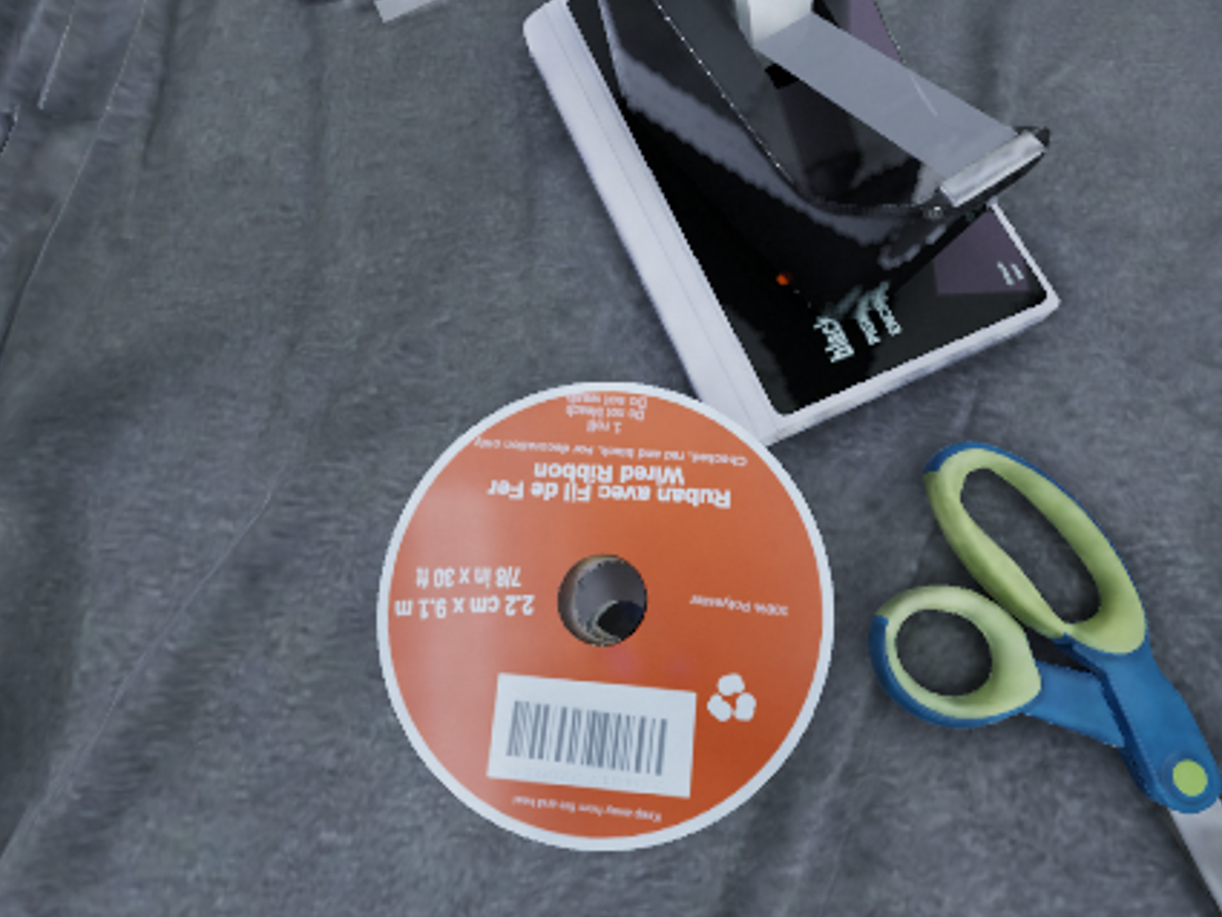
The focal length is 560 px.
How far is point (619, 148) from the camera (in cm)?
20.4
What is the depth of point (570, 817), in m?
0.11
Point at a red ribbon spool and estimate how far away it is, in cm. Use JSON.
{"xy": [682, 679], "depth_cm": 11.8}
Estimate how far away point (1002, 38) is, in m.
0.23
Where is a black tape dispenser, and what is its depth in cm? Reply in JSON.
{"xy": [823, 208], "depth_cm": 14.7}
